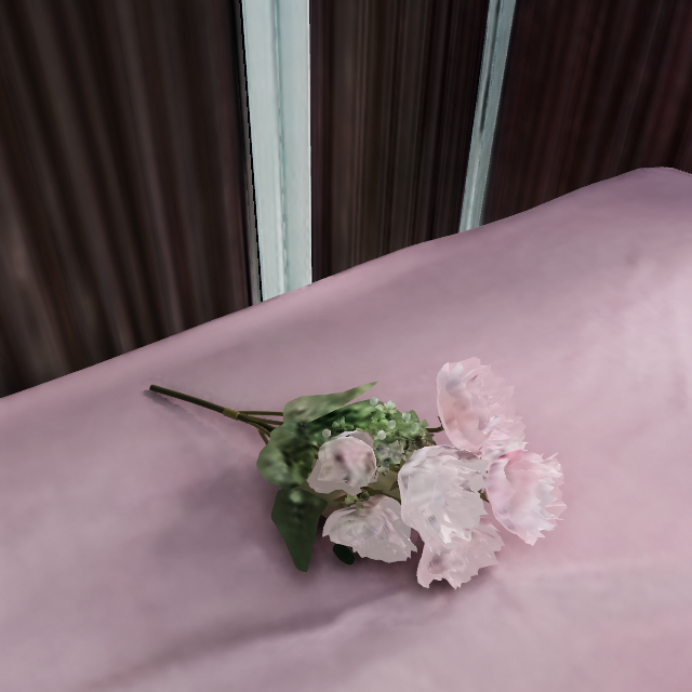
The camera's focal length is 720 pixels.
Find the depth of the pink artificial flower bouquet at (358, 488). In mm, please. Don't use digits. Three hundred ninety millimetres
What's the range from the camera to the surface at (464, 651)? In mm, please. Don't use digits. Three hundred sixty-six millimetres
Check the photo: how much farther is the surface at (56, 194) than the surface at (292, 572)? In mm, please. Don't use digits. One hundred forty millimetres
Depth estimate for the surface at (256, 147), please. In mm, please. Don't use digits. Six hundred nine millimetres
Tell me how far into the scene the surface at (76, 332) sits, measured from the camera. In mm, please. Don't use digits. Six hundred ten millimetres
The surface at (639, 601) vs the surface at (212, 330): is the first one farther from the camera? No
